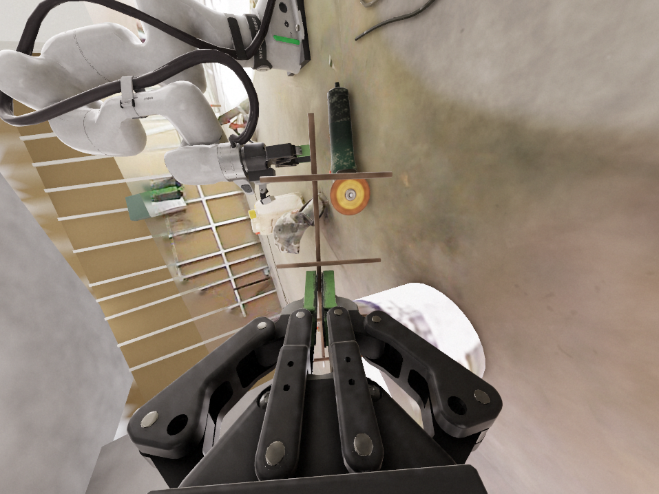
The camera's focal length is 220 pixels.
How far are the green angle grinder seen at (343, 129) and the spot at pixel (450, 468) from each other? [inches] 24.2 inches
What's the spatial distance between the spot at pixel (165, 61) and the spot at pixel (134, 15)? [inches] 3.2 inches
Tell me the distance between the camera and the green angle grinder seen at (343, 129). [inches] 21.8 inches
